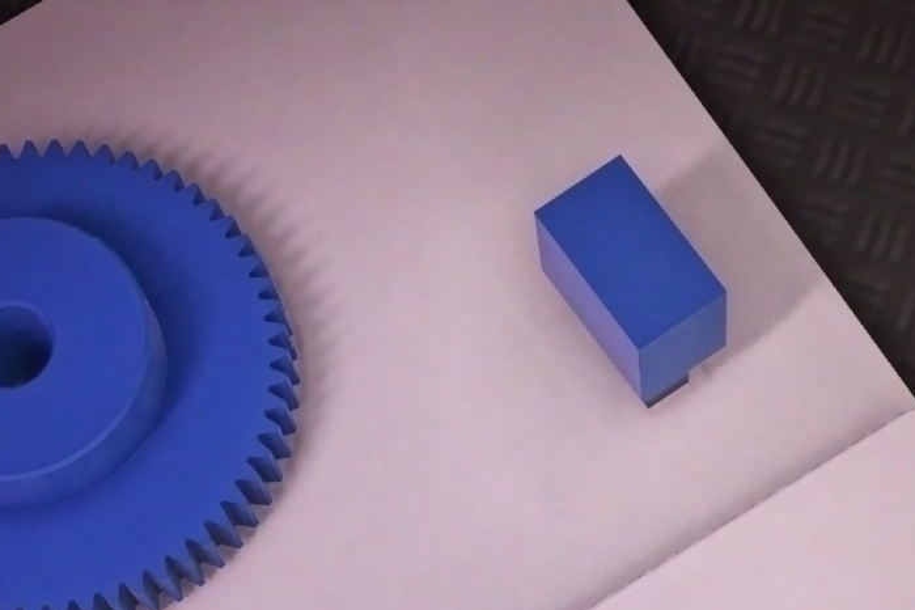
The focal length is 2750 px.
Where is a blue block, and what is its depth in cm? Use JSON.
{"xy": [604, 221], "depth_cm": 31.3}
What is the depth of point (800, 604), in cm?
31.0
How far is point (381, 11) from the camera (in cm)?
35.3
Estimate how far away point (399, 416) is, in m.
0.34
